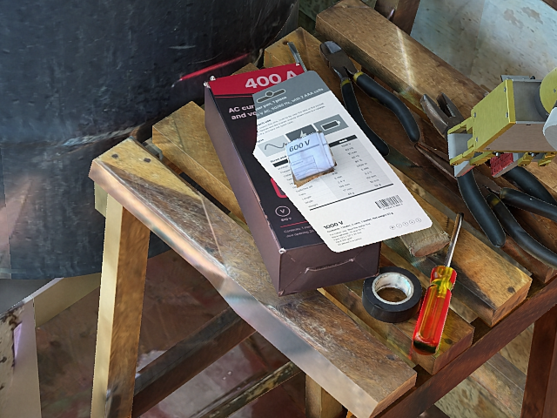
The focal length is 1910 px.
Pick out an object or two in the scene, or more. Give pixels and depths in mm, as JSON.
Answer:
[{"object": "black-handled diagonal cutters", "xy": [338, 66], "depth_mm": 1996}, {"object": "black pliers", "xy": [470, 189], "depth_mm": 1866}, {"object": "black tape roll", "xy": [403, 279], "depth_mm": 1805}, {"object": "small white block", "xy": [316, 149], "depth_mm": 1803}]

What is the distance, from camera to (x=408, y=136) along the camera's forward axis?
6.363ft

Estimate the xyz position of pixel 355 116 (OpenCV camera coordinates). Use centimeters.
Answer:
(7.9, -9.5, 194.8)

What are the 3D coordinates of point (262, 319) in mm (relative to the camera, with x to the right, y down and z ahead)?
(-15, 104, 1798)

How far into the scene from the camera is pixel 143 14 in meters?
1.862

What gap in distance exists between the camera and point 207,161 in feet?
6.283

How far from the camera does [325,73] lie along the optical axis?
79.02 inches

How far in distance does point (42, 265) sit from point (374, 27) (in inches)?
17.61

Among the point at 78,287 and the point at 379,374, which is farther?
the point at 78,287

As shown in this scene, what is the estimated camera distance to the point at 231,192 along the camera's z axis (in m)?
1.891

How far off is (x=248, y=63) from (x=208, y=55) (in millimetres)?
71

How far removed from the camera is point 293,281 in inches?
69.76

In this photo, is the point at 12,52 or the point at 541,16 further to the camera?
the point at 541,16

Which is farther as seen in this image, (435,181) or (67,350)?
(67,350)

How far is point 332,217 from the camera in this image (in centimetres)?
176.6

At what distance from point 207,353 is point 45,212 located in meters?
0.365

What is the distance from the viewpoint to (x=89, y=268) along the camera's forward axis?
6.933 feet

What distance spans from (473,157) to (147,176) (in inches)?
13.10
